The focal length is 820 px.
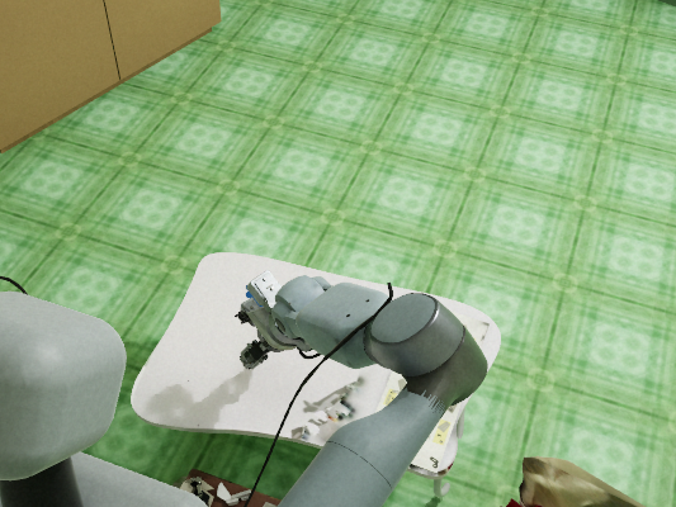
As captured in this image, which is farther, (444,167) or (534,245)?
(444,167)

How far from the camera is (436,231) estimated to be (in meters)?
2.188

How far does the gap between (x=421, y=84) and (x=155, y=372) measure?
1.469 meters

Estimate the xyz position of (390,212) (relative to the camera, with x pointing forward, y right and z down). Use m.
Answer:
(2.233, 0.142, -0.112)

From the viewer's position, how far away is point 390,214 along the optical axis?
7.303ft

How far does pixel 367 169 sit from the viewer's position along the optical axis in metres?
2.350

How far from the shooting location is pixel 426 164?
2371 millimetres

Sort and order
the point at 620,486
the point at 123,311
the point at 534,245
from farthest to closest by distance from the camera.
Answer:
the point at 534,245
the point at 123,311
the point at 620,486

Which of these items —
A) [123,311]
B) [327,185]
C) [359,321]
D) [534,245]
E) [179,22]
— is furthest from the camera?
[179,22]

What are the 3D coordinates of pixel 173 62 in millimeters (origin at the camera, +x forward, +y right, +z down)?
(2686, -542, -628)

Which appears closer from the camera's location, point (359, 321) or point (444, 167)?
point (359, 321)

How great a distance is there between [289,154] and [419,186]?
15.44 inches

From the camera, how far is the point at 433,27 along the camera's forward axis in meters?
2.865

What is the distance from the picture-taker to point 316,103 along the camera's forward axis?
100.60 inches

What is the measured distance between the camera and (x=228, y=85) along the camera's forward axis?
2.608m

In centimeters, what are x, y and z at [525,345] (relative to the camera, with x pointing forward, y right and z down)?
(193.9, 44.3, 21.7)

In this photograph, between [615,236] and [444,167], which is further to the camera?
[444,167]

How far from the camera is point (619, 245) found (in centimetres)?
216.9

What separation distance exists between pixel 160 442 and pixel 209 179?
0.835m

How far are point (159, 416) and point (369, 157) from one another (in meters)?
1.149

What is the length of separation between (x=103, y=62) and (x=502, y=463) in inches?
64.40

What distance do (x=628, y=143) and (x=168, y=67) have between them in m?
1.465

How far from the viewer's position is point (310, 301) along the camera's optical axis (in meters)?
1.220
